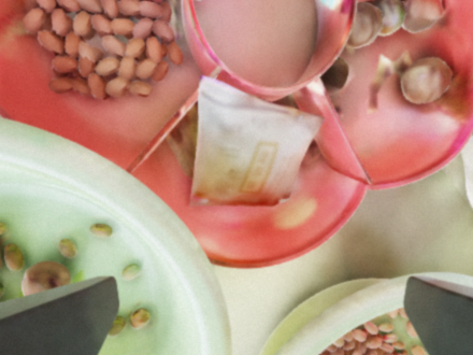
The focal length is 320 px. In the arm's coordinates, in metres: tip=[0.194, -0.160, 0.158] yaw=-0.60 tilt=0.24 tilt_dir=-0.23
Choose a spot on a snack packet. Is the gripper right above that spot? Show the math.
Snack packet: pixel (247, 153)
Spot straight below the gripper: (211, 195)
Gap right in the image ≈ 0.020 m
Gap up in the image ≈ 0.028 m
Image right, in the arm's axes = (cos(yaw), sin(yaw)) = (cos(-0.60), sin(-0.60)) = (0.825, -0.565)
Image up, in the arm's axes = (-sin(yaw), cos(yaw)) = (0.565, 0.825)
Move = gap right × image right + gap up × image up = 0.020 × (0.825, -0.565) + 0.028 × (0.565, 0.825) = (0.032, 0.012) m
New position = tip + move = (0.194, -0.160) + (0.032, 0.012) = (0.226, -0.148) m
Distance to move = √(0.032² + 0.012²) = 0.034 m
Lined up (within 0.02 m)? 0.034 ≥ 0.02, so no
